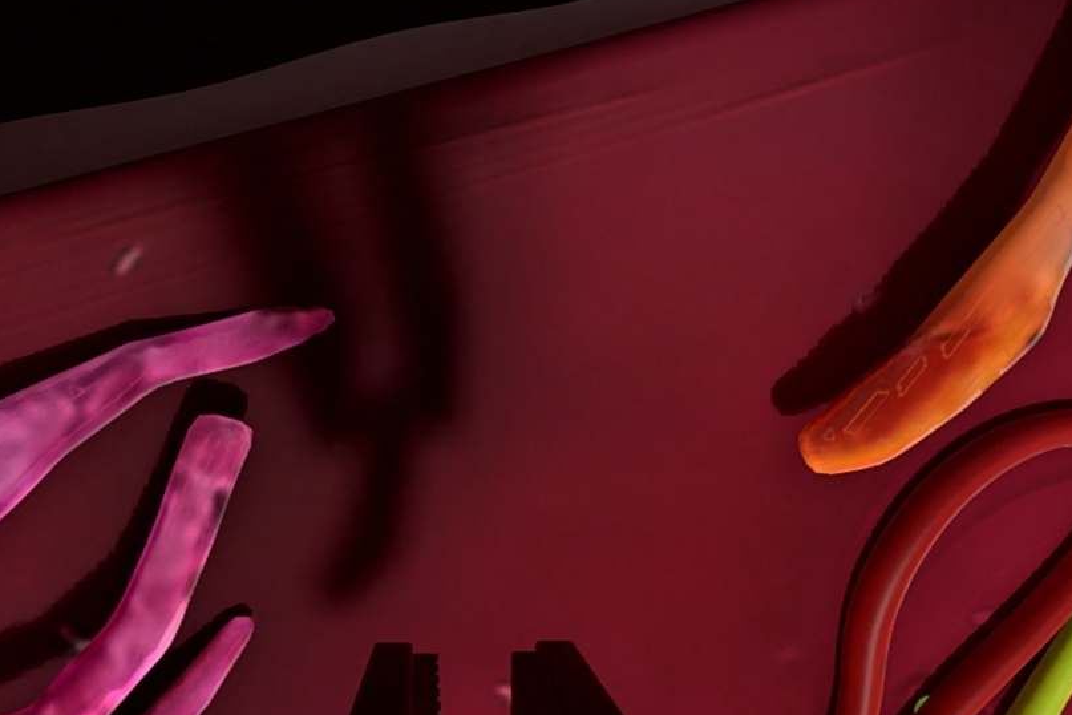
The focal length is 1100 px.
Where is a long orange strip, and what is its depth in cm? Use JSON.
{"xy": [984, 306], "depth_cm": 18.0}
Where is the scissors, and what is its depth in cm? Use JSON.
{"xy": [1056, 604], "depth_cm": 21.3}
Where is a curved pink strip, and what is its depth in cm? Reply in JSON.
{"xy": [215, 469], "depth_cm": 16.7}
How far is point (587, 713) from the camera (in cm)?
10.8
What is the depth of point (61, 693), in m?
0.17
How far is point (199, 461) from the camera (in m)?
0.17
